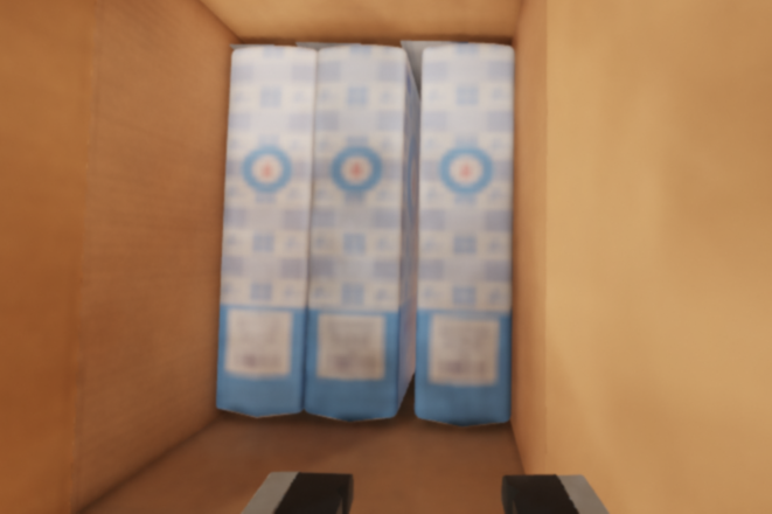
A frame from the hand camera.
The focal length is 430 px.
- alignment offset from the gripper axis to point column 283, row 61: 14 cm to the left, then 23 cm up
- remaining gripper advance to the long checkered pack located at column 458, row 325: 31 cm
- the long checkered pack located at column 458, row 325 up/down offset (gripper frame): 2 cm down
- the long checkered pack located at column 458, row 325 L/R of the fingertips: Right
